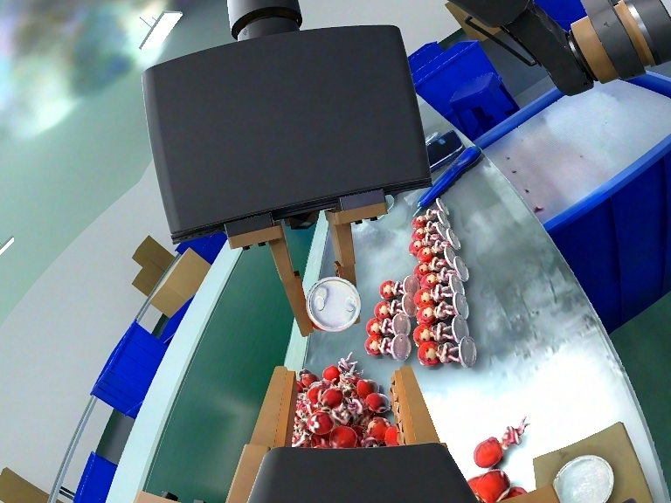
In the wrist camera image, what side-to-side and up-down translation aligns the tool tip with the spot at pixel (486, 15)?
[1] right: 0.109 meters, up: 0.183 meters
[2] left: 0.109 meters, up: 0.183 meters
[3] right: 0.109 meters, down: 0.183 meters
[4] left: 0.109 meters, down: 0.183 meters
1

Please find the distance between the spot at pixel (370, 377) and the gripper's fingertips.
[1] 0.198 meters
[2] 0.118 meters
[3] 0.070 meters
1

how much further forward from the jaw tips to the spot at pixel (486, 15)
[1] 0.139 meters
[2] 0.014 meters
[3] 0.030 meters
[4] 0.064 meters
1

From the fingertips, how far forward (along the gripper axis) is the spot at pixel (457, 364)?
[1] 0.044 meters
[2] 0.202 meters
[3] 0.021 meters
[4] 0.094 meters
4

